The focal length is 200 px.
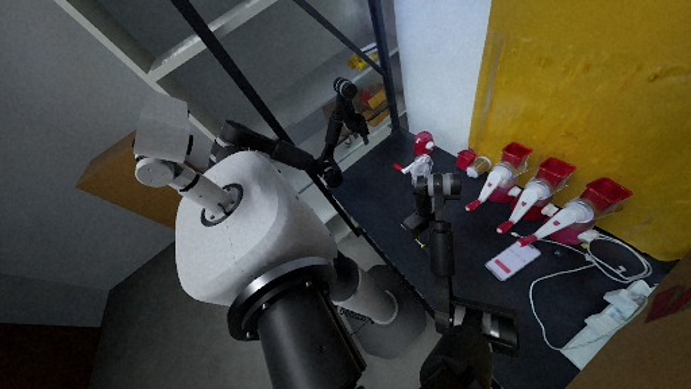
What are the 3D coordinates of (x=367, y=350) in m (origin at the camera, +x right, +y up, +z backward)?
(0.141, -0.988, -1.299)

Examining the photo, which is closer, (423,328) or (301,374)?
(301,374)

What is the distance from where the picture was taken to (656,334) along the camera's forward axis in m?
0.39

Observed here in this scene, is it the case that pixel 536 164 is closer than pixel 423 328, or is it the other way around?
pixel 536 164

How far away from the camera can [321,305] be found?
30.3 cm

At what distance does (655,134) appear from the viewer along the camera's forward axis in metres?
0.46

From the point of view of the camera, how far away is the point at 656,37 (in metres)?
0.38

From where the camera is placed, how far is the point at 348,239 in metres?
1.83

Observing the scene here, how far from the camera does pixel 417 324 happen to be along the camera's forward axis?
128.2 centimetres

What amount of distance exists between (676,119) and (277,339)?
0.85 m

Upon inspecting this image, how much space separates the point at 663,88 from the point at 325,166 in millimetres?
870

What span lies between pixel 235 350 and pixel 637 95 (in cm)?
241.9

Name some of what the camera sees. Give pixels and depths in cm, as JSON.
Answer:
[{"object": "white charger plug", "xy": [620, 299], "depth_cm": 53.1}, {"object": "smartphone", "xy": [512, 264], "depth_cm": 70.6}, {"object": "assembled red grater", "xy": [531, 203], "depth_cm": 66.6}]

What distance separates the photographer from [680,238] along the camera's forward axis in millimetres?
534

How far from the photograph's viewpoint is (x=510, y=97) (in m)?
0.67

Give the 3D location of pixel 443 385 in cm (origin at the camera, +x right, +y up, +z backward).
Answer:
(11.6, -22.7, -24.3)

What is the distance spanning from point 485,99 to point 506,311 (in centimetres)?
68.9

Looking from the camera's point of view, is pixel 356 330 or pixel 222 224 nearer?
pixel 222 224
